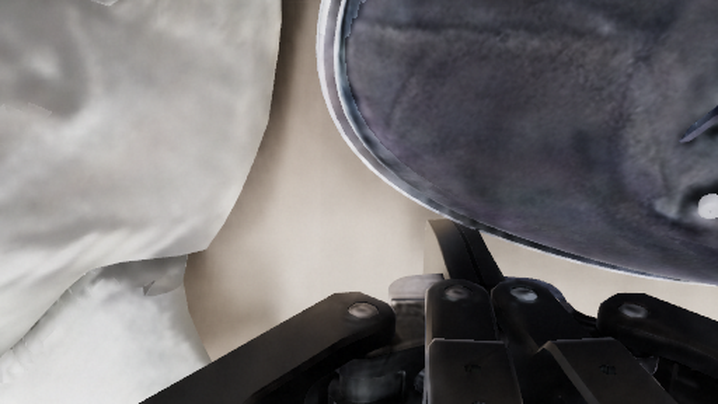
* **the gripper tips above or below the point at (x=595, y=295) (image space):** above
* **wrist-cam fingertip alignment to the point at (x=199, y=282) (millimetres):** left 65 / down 14
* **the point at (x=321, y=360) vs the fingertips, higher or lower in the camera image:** lower
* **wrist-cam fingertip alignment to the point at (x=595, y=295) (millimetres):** right 46 / down 20
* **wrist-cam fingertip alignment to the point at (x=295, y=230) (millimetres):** left 38 / up 1
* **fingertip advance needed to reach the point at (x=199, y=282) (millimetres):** 13
